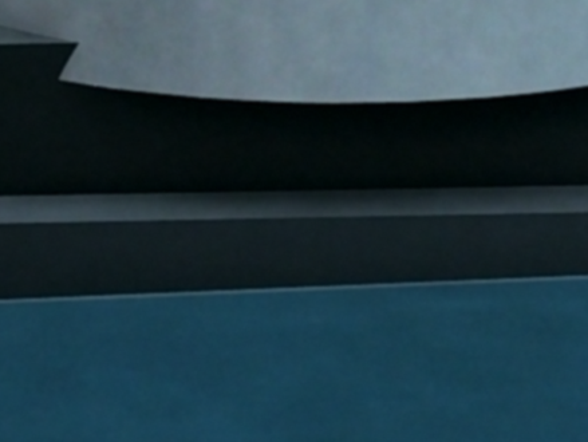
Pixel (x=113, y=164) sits 0.570m from the camera.
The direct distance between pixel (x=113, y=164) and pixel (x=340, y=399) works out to 0.078m.
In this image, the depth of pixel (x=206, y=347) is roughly 0.517m.
